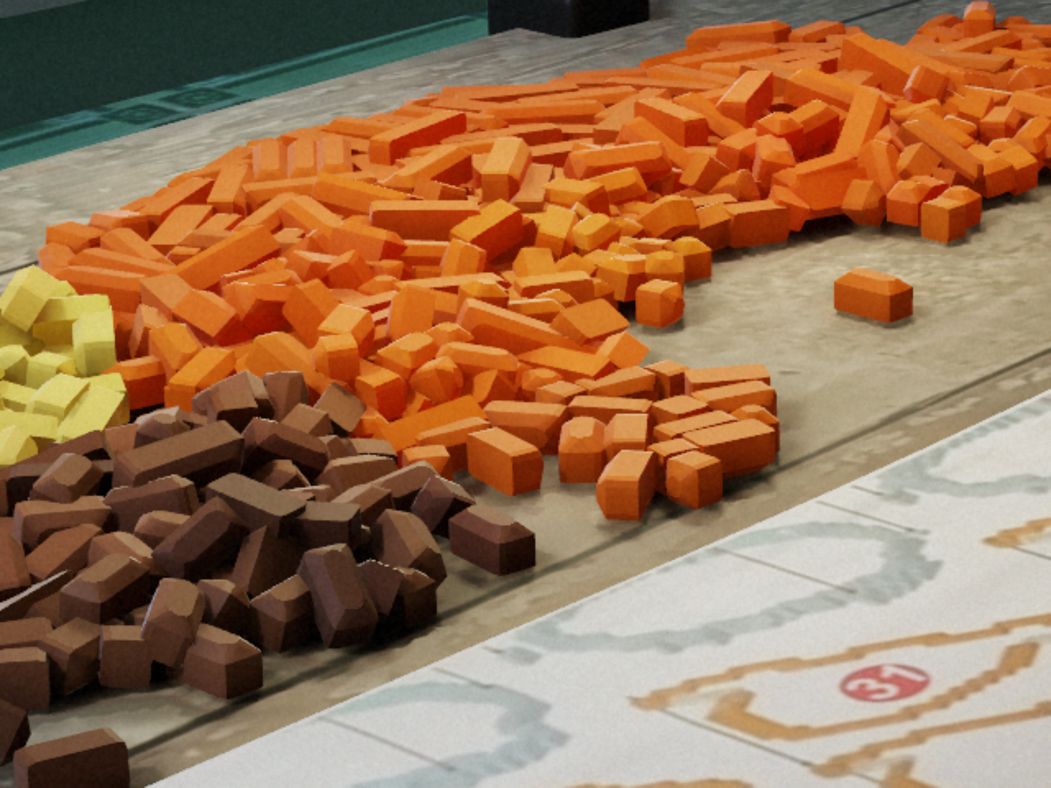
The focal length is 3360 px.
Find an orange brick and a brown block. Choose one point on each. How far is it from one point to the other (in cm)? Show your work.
Orange brick: pixel (626, 493), depth ≈ 54.6 cm
Brown block: pixel (508, 550), depth ≈ 52.7 cm
Gap in the image plane ≈ 2.1 cm
Depth gap = 54.6 - 52.7 = 1.9 cm
Straight-line distance = √(gap in the image plane² + depth gap²) = √(2.1² + 1.9²) = 2.8 cm
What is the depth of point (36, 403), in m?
0.578
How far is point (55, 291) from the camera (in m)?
0.633
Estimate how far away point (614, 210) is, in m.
0.689
